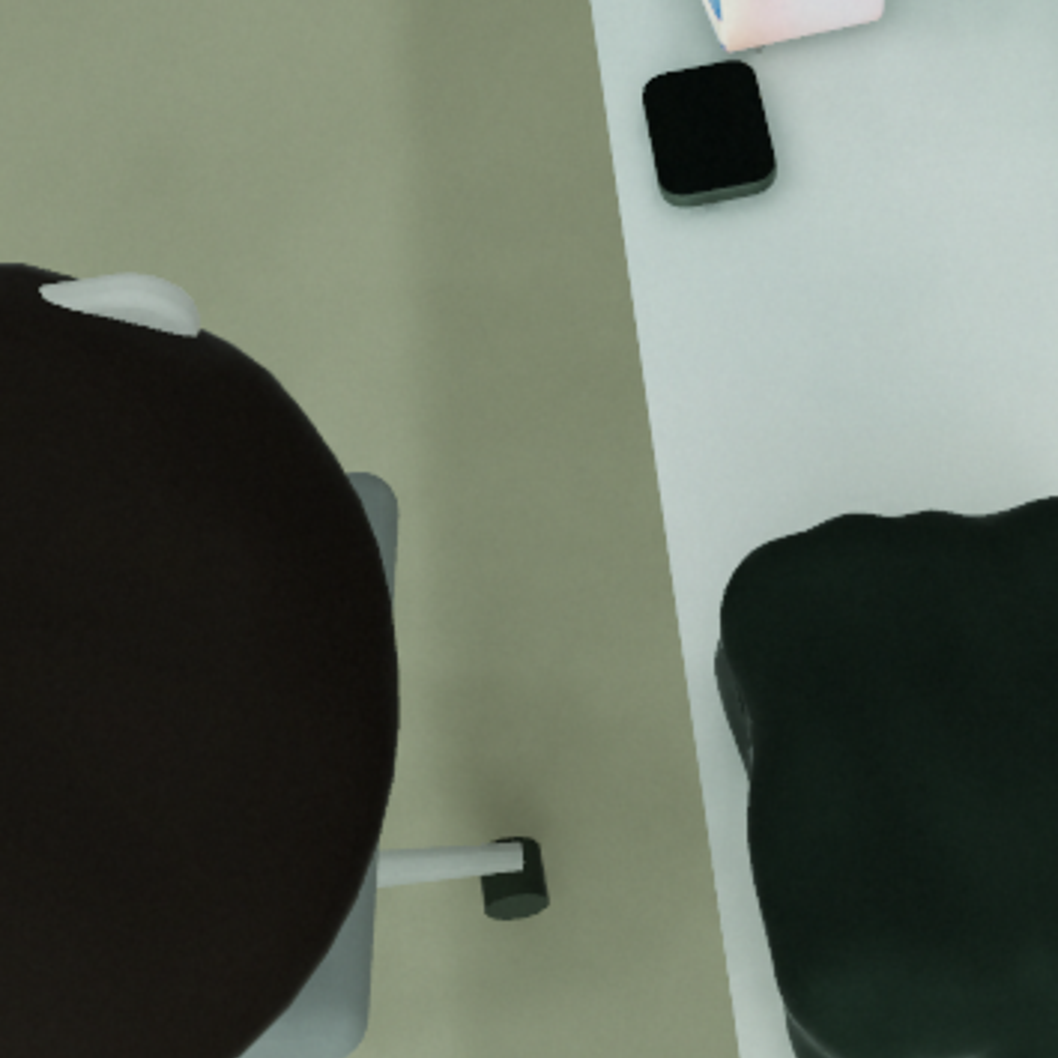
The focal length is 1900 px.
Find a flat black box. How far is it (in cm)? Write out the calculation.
Pixel: (718, 162)
Edge pixels: (651, 145), (767, 122)
Apparent size = √((767 - 651)² + (145 - 122)²) = 118 px
Physical size ≈ 7.0 cm
Depth = focal length · physical size / apparent size = 1900 · 7.0 / 118 = 112.7 cm
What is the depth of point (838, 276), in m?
1.083
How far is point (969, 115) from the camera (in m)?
1.129
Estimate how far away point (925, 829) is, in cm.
78.3
